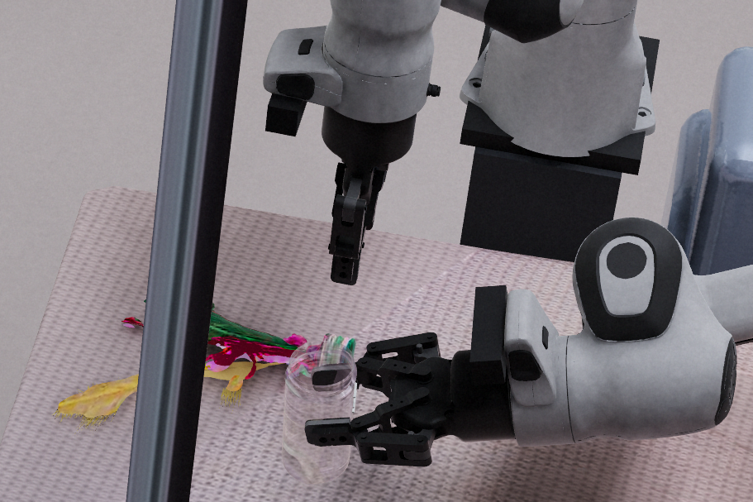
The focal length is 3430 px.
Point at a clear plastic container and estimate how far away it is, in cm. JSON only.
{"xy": [298, 396], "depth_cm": 277.4}
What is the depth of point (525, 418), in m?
2.750
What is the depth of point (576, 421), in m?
2.747
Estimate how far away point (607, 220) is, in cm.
325.2
